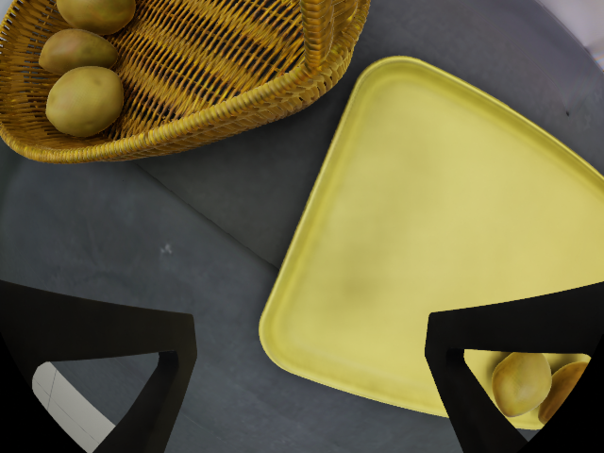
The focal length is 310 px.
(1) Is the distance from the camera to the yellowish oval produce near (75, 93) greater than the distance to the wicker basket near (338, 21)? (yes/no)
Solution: Yes.
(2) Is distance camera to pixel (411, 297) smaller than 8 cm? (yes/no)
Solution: No.
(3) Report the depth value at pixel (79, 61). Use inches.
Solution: 6.0 in.
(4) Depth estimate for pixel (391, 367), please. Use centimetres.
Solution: 20.1 cm.
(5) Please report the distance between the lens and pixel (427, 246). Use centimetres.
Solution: 18.7 cm.
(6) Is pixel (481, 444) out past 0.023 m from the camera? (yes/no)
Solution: Yes.
